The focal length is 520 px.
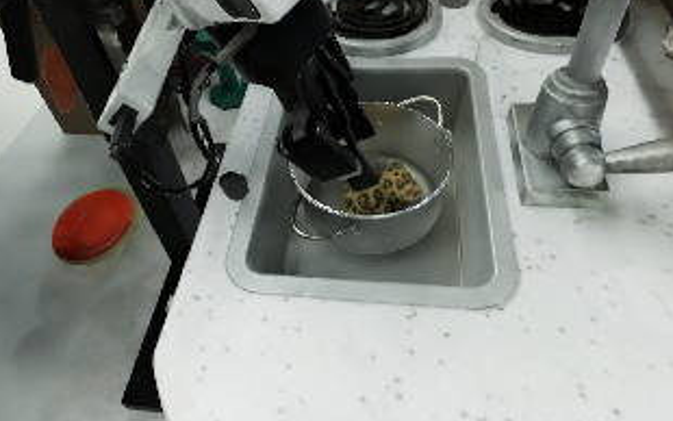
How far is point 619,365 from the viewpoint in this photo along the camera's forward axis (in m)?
0.296

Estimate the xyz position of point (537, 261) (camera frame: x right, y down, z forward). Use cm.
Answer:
(12.0, 2.8, 33.7)

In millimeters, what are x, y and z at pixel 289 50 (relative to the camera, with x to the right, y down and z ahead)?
(-31, -99, 304)

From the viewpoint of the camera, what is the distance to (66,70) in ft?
1.703

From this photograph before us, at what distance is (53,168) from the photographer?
1.243 meters

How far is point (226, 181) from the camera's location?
0.326 meters

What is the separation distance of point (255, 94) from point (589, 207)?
283 millimetres

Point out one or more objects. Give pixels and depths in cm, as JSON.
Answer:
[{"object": "red plate", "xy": [98, 220], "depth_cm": 109.0}, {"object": "tap lever", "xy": [591, 163], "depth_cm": 31.7}]

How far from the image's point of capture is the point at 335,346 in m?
0.309

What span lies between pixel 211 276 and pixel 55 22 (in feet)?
1.456

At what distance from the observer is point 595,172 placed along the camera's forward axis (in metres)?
0.318

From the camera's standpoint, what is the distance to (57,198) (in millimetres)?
1177

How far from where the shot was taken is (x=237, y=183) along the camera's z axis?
0.326 metres

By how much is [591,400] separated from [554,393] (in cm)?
1.7

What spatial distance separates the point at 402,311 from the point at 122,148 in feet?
0.617
